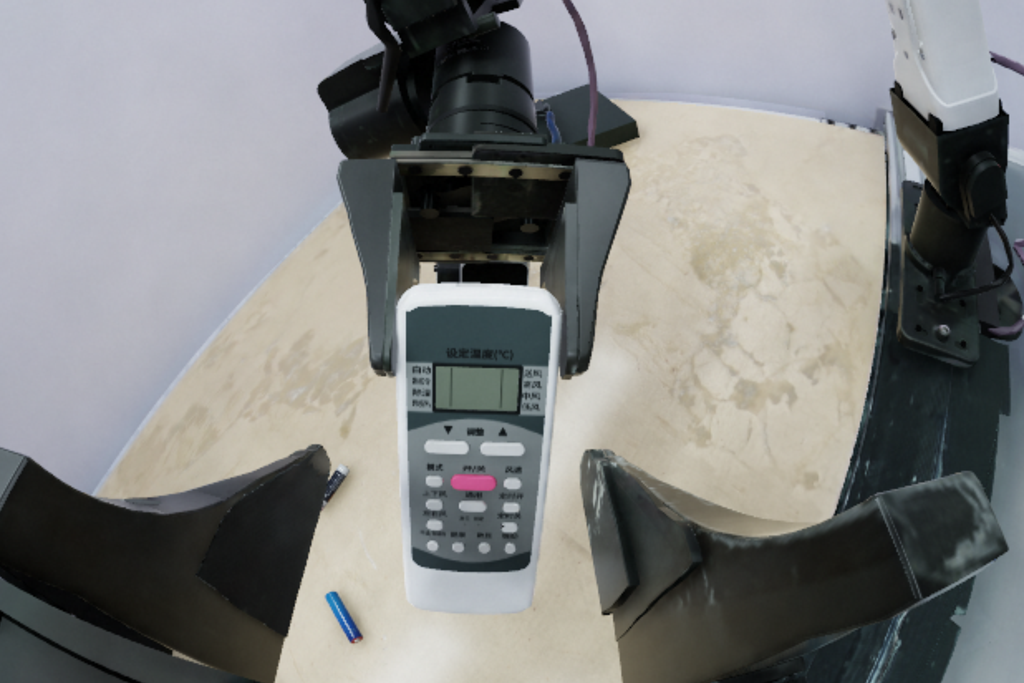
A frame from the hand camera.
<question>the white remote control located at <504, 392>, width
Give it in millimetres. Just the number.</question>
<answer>52</answer>
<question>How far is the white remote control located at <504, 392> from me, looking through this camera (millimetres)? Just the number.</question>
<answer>151</answer>
